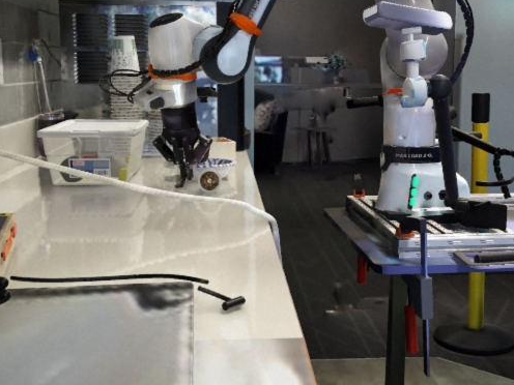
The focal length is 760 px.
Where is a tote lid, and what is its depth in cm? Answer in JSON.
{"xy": [60, 126], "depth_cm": 175.2}
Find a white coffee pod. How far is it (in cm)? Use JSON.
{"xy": [215, 180], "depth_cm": 156.1}
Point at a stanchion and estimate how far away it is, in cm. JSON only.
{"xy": [497, 342], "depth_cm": 300.6}
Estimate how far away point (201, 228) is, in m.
1.23
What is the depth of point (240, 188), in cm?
161.7
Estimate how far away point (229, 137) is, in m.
2.27
